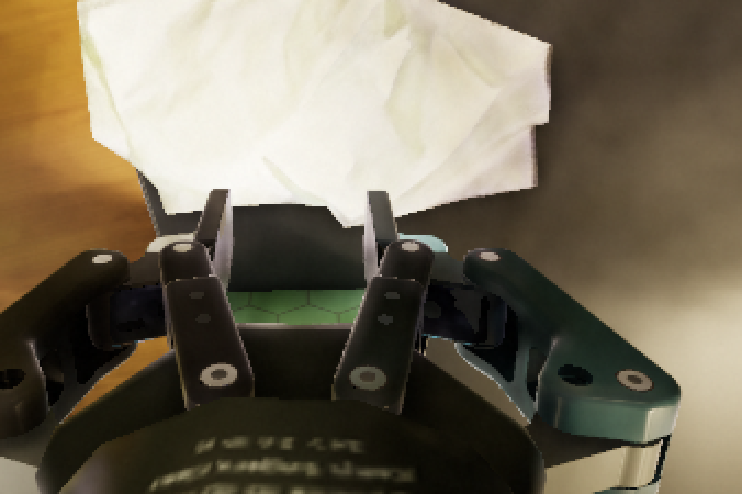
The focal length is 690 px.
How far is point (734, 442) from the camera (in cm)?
38.5
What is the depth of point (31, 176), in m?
1.045
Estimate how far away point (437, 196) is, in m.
0.319
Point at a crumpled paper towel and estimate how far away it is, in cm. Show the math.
Location: (277, 93)
Endpoints: (87, 103), (548, 103)
Size in the image = 548 − 87 = 461 px
Physical size ≈ 20.6 cm
Depth = focal length × physical size ÷ size in the image = 690 × 20.6 ÷ 461 = 30.8 cm
